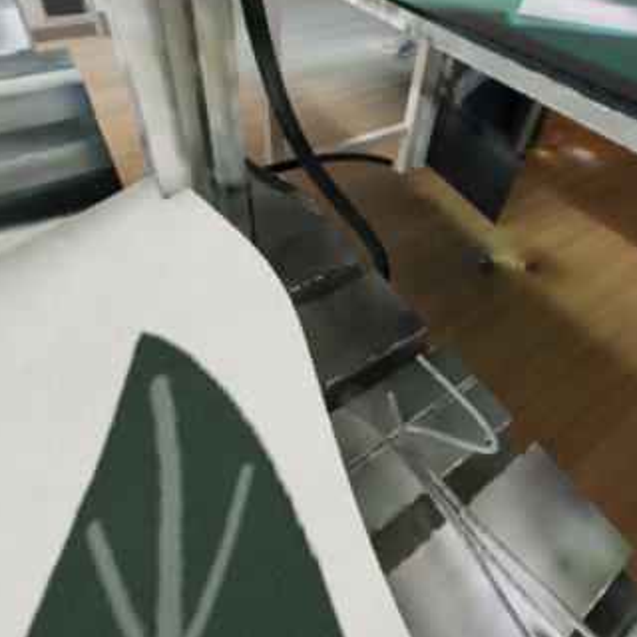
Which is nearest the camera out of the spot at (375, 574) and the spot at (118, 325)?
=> The spot at (375, 574)
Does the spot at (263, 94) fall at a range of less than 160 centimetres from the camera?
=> Yes
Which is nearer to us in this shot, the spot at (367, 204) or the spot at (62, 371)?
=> The spot at (62, 371)
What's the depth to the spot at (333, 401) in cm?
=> About 15.3 centimetres
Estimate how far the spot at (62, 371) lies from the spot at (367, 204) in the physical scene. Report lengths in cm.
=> About 126.8 centimetres
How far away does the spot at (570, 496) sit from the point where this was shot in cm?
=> About 12.7 centimetres
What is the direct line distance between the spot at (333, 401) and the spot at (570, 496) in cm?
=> About 7.3 centimetres
